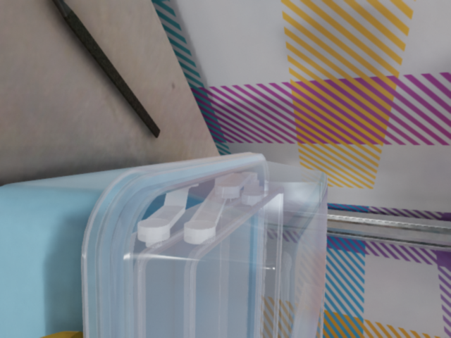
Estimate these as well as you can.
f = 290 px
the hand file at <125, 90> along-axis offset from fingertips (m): 0.107
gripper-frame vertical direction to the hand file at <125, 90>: up
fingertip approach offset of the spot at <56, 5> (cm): 7.2
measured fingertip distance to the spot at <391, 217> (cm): 38.6
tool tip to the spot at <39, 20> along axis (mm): 69
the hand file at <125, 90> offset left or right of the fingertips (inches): 2.4 left
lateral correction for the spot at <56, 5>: left
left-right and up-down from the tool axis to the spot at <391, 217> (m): 0.220 right / 0.090 down
